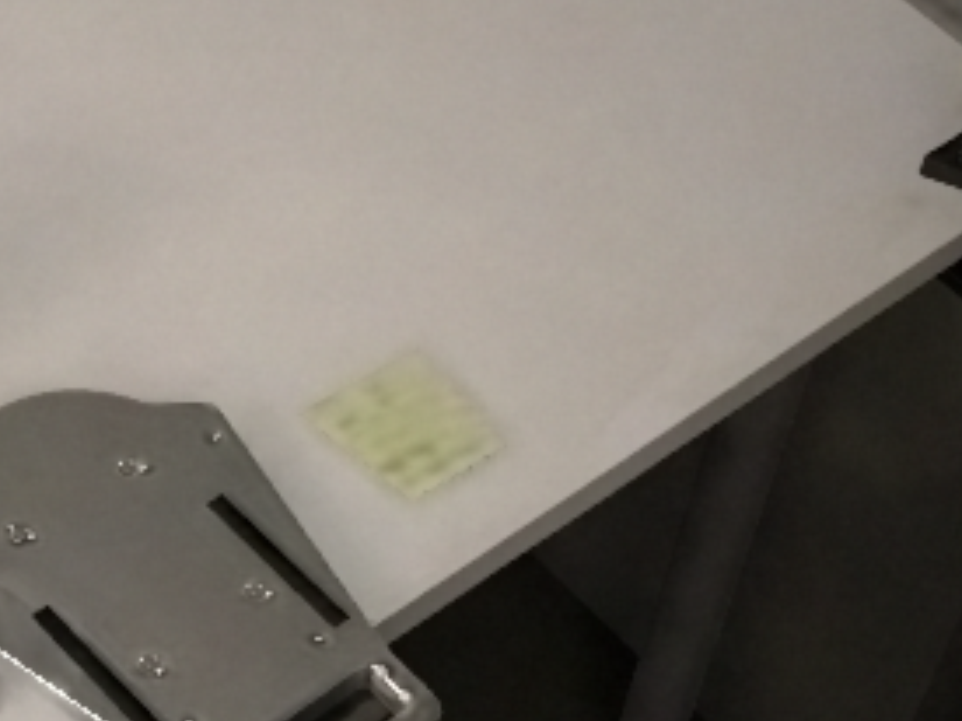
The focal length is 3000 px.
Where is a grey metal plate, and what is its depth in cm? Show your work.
Position in the image: (155, 642)
Endpoints: (43, 703), (293, 516)
Apparent size = √((293 - 43)² + (703 - 516)²) = 312 px
Real size ≈ 16.2 cm
Depth = focal length · real size / apparent size = 3000 · 16.2 / 312 = 155.8 cm
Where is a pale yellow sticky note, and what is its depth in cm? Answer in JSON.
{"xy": [369, 421], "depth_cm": 155.7}
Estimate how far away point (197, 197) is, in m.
1.65
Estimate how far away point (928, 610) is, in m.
2.03
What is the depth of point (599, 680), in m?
2.36
